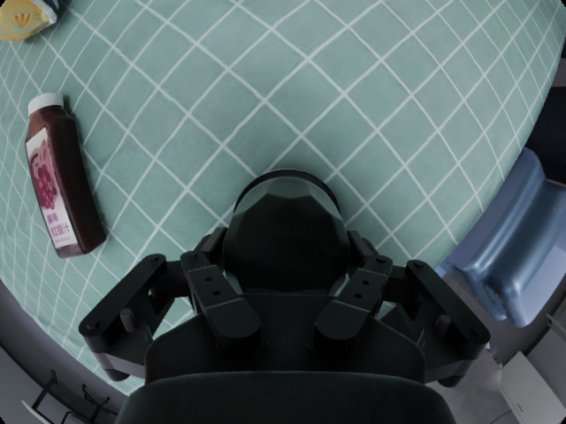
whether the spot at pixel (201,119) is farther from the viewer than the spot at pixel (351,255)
Yes
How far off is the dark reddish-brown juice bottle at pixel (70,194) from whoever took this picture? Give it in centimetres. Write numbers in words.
Fifteen centimetres
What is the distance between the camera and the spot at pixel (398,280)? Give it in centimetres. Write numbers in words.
Ten centimetres
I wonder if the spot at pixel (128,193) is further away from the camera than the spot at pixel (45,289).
No
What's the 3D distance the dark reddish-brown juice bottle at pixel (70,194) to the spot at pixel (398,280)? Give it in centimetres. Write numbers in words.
Twenty-five centimetres
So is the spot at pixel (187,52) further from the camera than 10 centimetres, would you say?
Yes
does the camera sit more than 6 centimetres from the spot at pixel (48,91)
Yes
